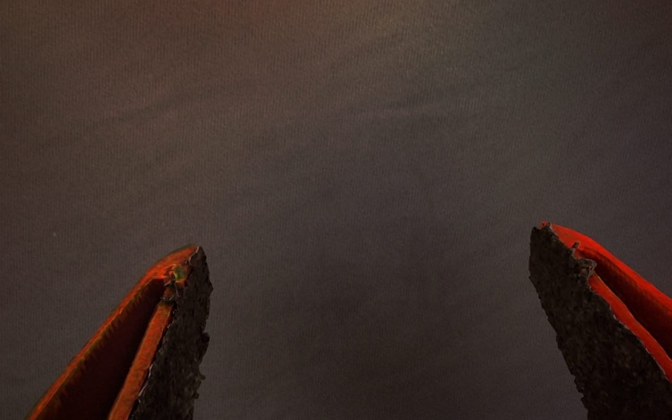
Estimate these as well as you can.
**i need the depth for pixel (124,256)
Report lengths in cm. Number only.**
21.9

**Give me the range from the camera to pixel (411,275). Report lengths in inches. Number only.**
8.8

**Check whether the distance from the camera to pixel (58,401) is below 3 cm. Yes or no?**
no

